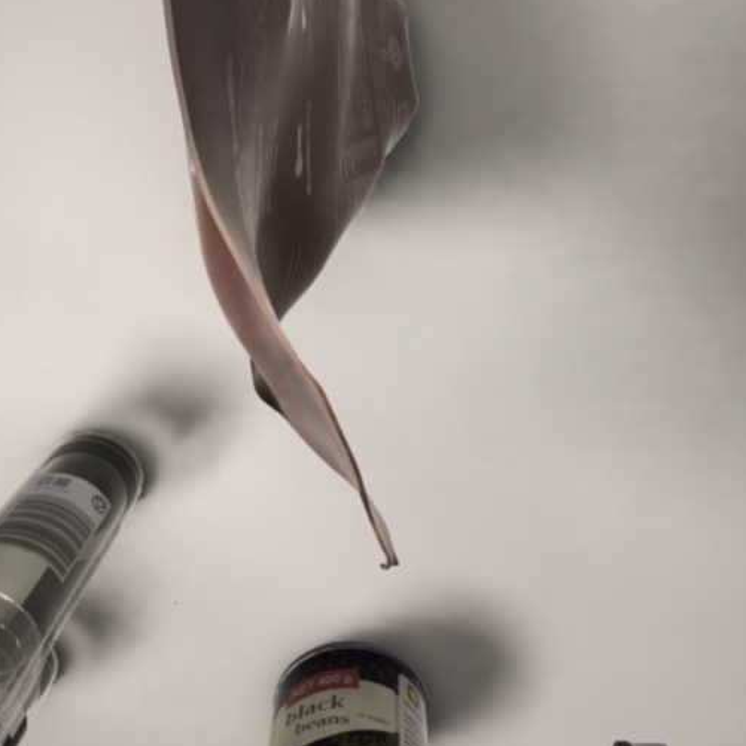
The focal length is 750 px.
- To center the gripper's aim on the brown pouch located at column 253, row 24, which vertical direction in the camera picture?
- up
- To center the gripper's aim on pixel column 350, row 687, which vertical direction in the camera picture?
- down
- To center the gripper's aim on pixel column 280, row 209, which vertical direction in the camera picture?
- up
